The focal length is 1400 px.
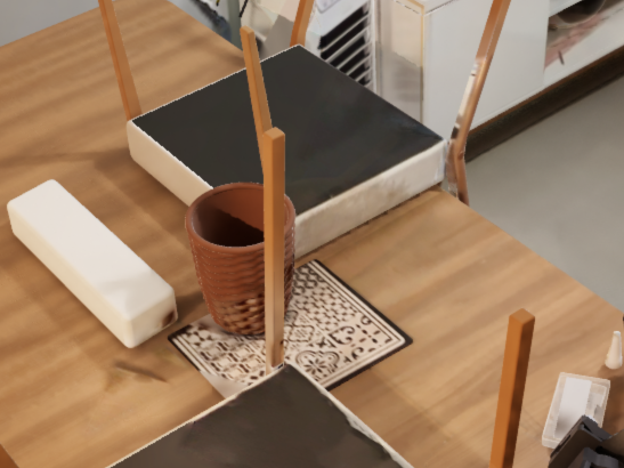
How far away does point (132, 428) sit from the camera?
201.4 centimetres

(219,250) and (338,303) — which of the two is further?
(338,303)

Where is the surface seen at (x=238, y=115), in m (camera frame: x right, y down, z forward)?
(-0.128, -0.206, 2.456)

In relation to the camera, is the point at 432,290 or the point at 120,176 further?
the point at 120,176

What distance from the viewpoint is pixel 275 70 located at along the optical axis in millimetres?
2563

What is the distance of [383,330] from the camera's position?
2145mm

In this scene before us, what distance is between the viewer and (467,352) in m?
2.10

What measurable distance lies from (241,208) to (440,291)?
34.3cm

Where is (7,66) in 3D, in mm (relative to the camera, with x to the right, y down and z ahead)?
(-605, -332, 2783)

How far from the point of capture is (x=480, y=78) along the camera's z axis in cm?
230.8

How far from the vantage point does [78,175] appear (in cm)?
249.3

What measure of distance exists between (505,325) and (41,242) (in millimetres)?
752

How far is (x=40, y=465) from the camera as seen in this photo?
6.455ft

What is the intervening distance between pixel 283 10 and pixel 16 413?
1.47 metres

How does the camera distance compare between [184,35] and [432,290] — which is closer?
[432,290]

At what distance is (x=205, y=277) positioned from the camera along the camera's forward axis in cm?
207.9

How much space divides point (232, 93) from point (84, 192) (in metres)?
0.32
